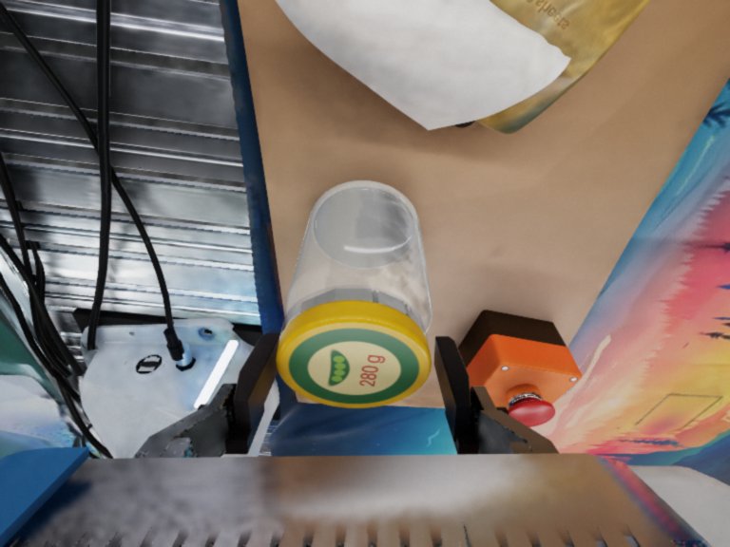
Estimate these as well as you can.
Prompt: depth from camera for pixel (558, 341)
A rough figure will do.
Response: Depth: 33 cm.

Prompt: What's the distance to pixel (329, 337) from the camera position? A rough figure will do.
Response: It's 15 cm away.

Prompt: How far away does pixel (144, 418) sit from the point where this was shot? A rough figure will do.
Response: Roughly 32 cm from the viewpoint.

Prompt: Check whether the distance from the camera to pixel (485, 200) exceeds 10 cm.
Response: yes

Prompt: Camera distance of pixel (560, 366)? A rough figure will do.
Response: Maybe 31 cm.

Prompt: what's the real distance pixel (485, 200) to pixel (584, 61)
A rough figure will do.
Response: Looks like 11 cm.

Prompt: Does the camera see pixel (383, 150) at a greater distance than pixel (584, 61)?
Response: yes

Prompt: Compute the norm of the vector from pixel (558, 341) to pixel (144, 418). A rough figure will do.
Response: My estimate is 38 cm.

